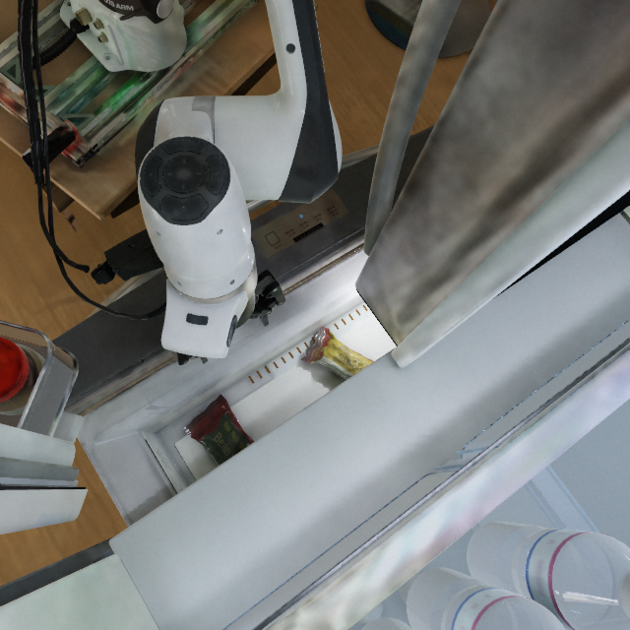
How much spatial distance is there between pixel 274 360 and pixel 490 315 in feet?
1.14

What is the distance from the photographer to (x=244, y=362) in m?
0.83

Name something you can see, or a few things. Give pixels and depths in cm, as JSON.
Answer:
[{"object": "refrigerator door", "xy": [456, 242], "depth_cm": 50.4}, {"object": "packet", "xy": [327, 354], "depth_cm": 89.4}]

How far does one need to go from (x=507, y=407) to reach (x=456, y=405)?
0.07 metres

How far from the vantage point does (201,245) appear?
1.431 ft

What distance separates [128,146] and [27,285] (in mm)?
837

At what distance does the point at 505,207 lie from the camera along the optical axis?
421 mm

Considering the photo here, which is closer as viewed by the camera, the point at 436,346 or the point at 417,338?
the point at 417,338

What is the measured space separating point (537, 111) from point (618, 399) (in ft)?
0.93

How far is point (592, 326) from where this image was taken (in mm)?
782

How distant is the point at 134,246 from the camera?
0.59 m

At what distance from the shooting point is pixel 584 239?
0.82 m

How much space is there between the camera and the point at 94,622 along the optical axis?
0.45 meters

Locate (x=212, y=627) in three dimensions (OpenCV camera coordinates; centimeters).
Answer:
(-11.5, 34.9, 61.6)

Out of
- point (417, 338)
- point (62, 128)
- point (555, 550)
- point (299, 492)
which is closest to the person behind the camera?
point (555, 550)

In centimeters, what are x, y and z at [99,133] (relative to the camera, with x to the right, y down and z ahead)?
(-35.7, -30.1, 91.4)

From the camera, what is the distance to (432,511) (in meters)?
0.45

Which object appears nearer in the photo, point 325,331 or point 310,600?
point 310,600
